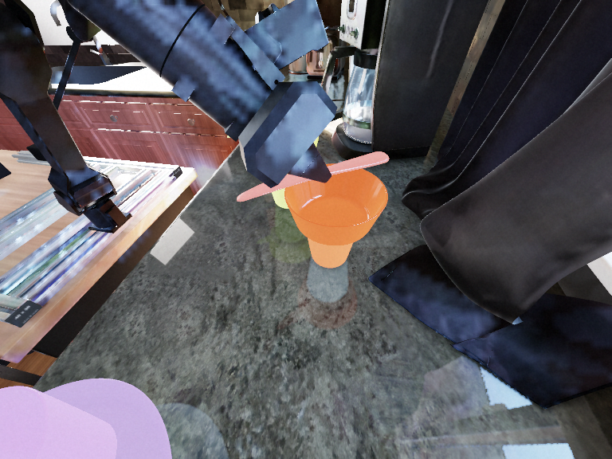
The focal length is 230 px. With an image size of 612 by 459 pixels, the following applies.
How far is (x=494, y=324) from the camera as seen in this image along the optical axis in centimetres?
28.0

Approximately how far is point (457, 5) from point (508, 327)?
493 millimetres

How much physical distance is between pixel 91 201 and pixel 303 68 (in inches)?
44.56

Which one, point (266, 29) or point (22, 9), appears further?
point (22, 9)

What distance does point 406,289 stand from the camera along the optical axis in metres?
0.319

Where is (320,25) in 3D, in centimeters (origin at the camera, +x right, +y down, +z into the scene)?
(1.1, -14.6, 16.3)

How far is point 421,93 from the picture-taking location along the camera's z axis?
464 mm

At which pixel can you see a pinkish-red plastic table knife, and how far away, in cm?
(364, 162), 24.8 cm

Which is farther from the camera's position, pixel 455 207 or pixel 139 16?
pixel 455 207

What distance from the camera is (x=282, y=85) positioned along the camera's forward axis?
133 millimetres

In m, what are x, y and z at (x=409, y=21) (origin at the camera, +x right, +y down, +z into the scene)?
(0.171, -0.345, 0.380)

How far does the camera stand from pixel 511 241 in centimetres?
21.1

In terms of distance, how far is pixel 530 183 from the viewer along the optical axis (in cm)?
20.3

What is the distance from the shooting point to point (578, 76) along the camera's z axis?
0.266 meters

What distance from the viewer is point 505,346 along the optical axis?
0.261m

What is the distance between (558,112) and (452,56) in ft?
0.720

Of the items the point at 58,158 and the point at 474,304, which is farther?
the point at 58,158

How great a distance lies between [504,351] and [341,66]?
4.108 ft
